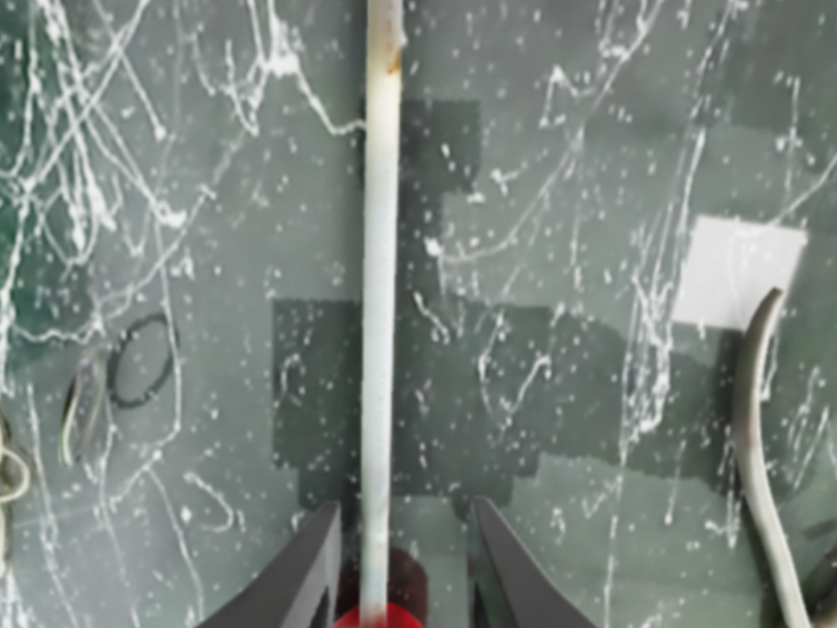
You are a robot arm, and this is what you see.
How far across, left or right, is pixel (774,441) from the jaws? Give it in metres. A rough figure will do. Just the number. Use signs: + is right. +0.07
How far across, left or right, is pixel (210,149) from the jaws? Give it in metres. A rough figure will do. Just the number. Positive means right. -0.03
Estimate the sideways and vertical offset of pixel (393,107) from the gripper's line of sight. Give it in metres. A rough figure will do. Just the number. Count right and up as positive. [+0.00, +0.08]
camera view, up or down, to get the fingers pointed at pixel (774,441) up
